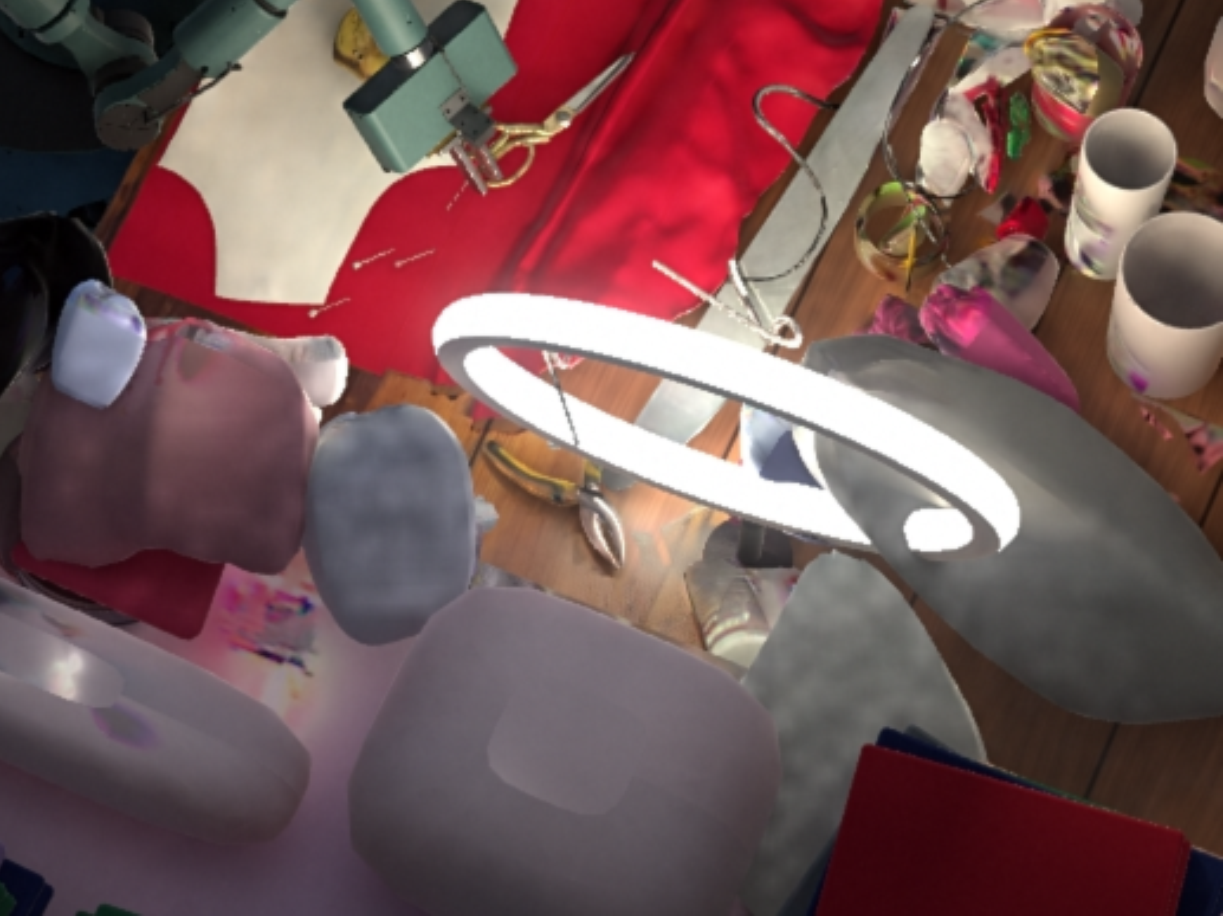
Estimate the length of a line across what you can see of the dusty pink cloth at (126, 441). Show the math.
True span ≈ 24.8 cm
Edge pixels: (21, 437), (314, 449)
Apparent span = √((314 - 21)² + (449 - 437)²) = 293 px
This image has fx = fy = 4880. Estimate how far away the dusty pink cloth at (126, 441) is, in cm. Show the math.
Depth = focal length × true span / apparent span = 4880 × 24.8 / 293 = 413.1 cm
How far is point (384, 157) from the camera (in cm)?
435.1
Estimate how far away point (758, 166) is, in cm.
447.5
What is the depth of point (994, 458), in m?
4.152
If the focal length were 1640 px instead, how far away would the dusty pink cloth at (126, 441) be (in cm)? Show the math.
Depth = focal length × true span / apparent span = 1640 × 24.8 / 293 = 138.8 cm
